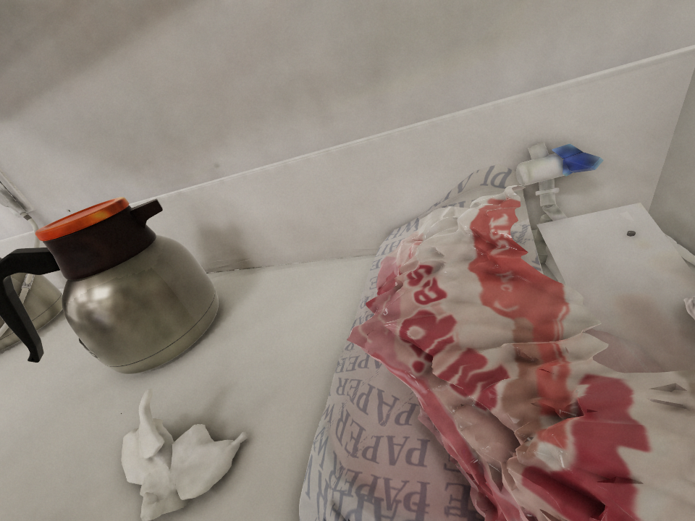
Question: Which of the crumpled white tissue @ (198, 464) and the steel coffee pot @ (122, 295) is at the front, depth-wise?
(a) the crumpled white tissue
(b) the steel coffee pot
Answer: a

Question: Which is closest to the camera between point (557, 323) and point (335, 428)?
(a) point (557, 323)
(b) point (335, 428)
Answer: a

Question: Measure how far the steel coffee pot @ (122, 295) and point (525, 73) are from each other.
(a) 83.4cm
(b) 44.8cm
Answer: b

Question: Which would the camera see as farther away: point (457, 519) or point (525, 73)?
(a) point (457, 519)
(b) point (525, 73)
Answer: b

Question: Which is at less depth: point (213, 306) or point (318, 417)?
(a) point (318, 417)
(b) point (213, 306)
Answer: a

Question: From the camera, how far is point (300, 514)?
(a) 60.6cm
(b) 15.3cm
(c) 30.5cm
Answer: b

Question: Based on this photo, what's the distance between point (457, 519) and the crumpled white tissue @ (198, 464)?
(a) 67.9cm
(b) 34.1cm
(c) 17.1cm
Answer: c

